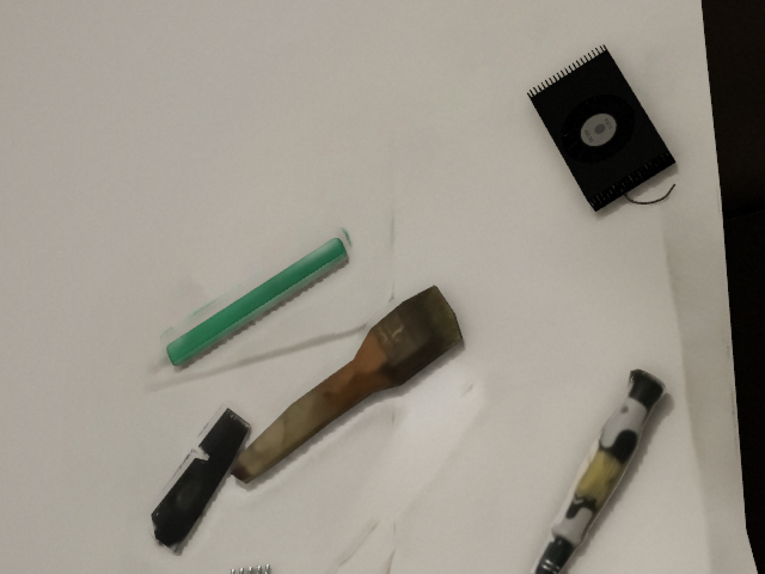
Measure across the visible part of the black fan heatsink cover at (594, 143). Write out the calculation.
Real size ~ 5.5 cm
Endpoints: (565, 162), (646, 113)
Size in pixels = sqrt((646 - 565)**2 + (162 - 113)**2) = 95 px
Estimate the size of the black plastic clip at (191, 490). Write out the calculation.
Real size ~ 8.8 cm
Endpoints: (159, 540), (240, 417)
Size in pixels = sqrt((240 - 159)**2 + (540 - 417)**2) = 147 px
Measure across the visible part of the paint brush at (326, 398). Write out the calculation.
Real size ~ 16.3 cm
Endpoints: (230, 471), (450, 307)
Size in pixels = sqrt((450 - 230)**2 + (471 - 307)**2) = 274 px
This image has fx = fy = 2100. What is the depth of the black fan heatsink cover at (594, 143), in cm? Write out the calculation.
Depth = focal length * real size / size in pixels = 2100 * 5.5 / 95 = 121.6 cm
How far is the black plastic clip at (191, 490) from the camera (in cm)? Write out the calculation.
Depth = focal length * real size / size in pixels = 2100 * 8.8 / 147 = 125.7 cm
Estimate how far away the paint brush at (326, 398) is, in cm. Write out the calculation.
Depth = focal length * real size / size in pixels = 2100 * 16.3 / 274 = 124.9 cm
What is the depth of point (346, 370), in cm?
124.7
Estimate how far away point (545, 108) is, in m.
1.264
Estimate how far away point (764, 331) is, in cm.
160.9
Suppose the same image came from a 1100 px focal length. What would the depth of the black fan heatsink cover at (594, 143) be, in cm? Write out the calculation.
Depth = focal length * real size / size in pixels = 1100 * 5.5 / 95 = 63.7 cm
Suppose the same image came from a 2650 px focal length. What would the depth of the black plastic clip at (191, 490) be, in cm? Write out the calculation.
Depth = focal length * real size / size in pixels = 2650 * 8.8 / 147 = 158.6 cm
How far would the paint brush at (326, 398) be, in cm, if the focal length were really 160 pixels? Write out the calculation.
Depth = focal length * real size / size in pixels = 160 * 16.3 / 274 = 9.5 cm
